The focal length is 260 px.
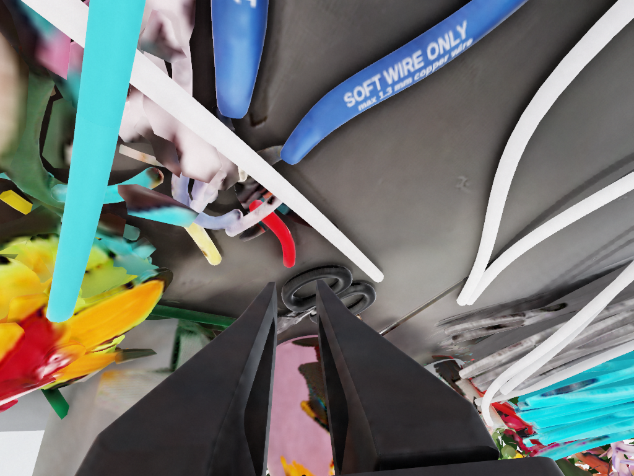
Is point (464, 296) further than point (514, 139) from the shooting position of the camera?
Yes

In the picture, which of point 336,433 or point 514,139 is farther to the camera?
point 514,139

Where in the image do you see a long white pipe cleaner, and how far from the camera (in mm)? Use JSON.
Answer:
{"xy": [155, 82], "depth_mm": 61}

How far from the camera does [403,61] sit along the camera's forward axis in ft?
0.26

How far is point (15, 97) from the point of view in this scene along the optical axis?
0.06m

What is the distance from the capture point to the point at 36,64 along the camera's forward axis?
6.5 centimetres

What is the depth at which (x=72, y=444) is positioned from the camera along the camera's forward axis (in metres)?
0.11

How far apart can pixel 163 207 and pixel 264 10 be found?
60 millimetres

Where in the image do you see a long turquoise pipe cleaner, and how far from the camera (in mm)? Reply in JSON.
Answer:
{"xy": [113, 56], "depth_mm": 39}

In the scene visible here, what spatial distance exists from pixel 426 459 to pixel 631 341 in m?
0.28

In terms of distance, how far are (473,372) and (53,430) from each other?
0.27 meters

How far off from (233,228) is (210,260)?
0.03m

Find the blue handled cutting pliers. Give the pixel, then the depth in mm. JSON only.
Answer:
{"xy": [366, 90], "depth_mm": 84}

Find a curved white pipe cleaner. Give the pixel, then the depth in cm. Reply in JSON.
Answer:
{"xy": [624, 16], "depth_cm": 8.0}

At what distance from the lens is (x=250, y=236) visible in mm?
125

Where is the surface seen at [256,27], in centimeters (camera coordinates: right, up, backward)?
(-1.6, 5.5, -6.9)

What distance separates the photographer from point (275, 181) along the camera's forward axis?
91 millimetres

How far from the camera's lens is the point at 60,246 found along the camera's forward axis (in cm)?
6.0

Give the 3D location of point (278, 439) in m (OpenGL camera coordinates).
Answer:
(-0.025, -0.132, -0.173)

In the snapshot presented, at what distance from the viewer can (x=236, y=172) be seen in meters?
0.10

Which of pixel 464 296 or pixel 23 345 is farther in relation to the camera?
pixel 464 296
